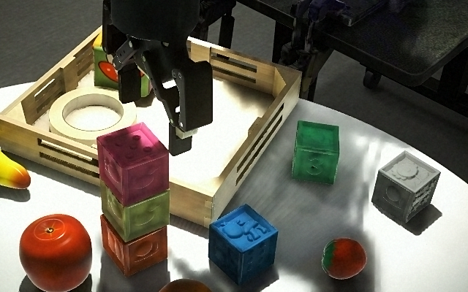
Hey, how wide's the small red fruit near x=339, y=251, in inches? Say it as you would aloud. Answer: two inches
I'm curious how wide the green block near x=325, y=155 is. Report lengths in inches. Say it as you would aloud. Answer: two inches
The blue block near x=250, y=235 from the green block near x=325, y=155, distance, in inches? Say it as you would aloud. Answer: seven inches
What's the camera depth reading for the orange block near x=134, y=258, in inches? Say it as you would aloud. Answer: thirty-three inches
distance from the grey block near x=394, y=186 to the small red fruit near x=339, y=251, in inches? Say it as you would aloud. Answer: five inches
